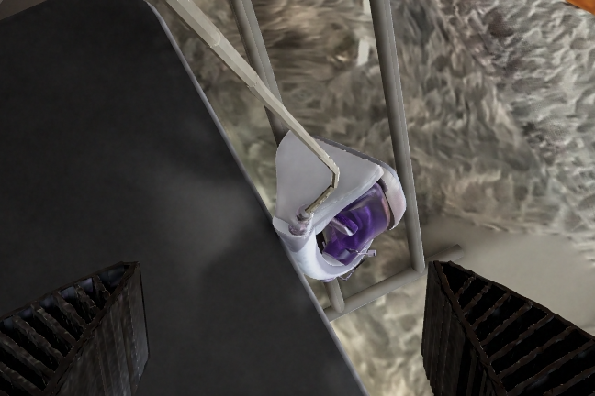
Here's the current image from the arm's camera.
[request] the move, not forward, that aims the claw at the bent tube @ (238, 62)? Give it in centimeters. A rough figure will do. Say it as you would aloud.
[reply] Two centimetres left, four centimetres up.
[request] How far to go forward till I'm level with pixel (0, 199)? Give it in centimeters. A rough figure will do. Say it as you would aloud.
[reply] Thirty-two centimetres.
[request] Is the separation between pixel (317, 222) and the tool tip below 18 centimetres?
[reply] No.
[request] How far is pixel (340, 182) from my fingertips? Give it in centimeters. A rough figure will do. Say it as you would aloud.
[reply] Thirty-three centimetres.
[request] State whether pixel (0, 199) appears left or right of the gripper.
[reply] Left.
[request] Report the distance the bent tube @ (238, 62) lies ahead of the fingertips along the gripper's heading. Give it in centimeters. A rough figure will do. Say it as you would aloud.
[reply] Seven centimetres.
